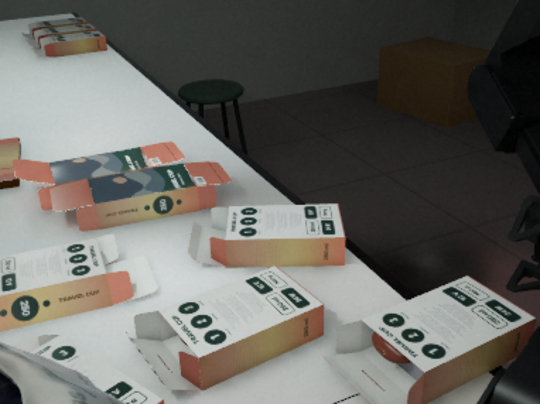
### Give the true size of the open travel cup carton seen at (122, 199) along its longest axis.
About 32.6 cm.

